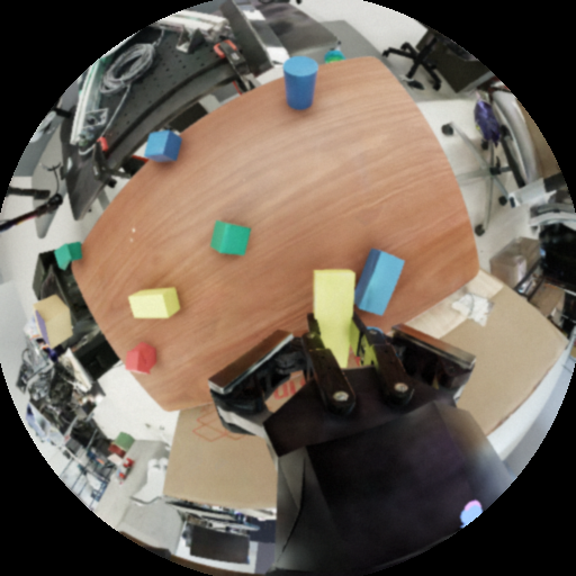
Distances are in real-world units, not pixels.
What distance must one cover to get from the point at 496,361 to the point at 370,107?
0.317m

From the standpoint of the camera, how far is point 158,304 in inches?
7.85

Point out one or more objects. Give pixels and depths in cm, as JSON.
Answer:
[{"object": "red cube", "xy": [150, 352], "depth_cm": 23.9}, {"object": "blue cube", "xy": [160, 149], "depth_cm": 15.0}, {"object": "grey chair", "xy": [486, 167], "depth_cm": 58.9}, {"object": "green block", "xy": [230, 243], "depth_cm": 19.2}, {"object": "crumpled tape", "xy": [473, 304], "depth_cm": 19.7}]

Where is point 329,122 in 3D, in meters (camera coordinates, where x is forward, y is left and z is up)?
(0.165, -0.044, 0.176)

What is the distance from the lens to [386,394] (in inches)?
2.68

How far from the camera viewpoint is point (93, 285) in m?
0.230

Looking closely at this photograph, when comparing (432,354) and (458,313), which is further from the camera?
(458,313)

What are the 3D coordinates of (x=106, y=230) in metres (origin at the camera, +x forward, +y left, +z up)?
(0.204, 0.261, 0.083)

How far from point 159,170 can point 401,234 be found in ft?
0.953

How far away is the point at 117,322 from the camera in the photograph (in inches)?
9.67

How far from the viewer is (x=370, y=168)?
178 millimetres

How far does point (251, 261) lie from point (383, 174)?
0.171 m

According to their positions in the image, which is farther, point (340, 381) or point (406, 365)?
point (406, 365)

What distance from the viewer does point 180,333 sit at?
0.242m

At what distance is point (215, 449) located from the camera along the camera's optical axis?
0.723 feet

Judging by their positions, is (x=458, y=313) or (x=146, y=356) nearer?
(x=458, y=313)

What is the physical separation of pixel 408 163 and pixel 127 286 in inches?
15.34

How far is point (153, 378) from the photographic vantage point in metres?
0.273
